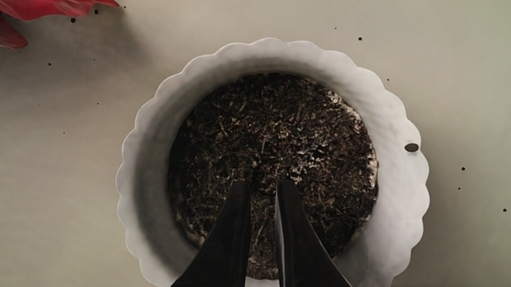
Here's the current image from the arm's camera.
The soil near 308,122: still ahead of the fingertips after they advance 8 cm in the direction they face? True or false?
False.
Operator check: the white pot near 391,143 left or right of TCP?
right
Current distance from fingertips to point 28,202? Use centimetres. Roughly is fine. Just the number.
17
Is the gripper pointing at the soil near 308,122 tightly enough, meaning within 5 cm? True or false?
True.
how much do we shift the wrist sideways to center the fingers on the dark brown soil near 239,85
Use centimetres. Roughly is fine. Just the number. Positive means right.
-1
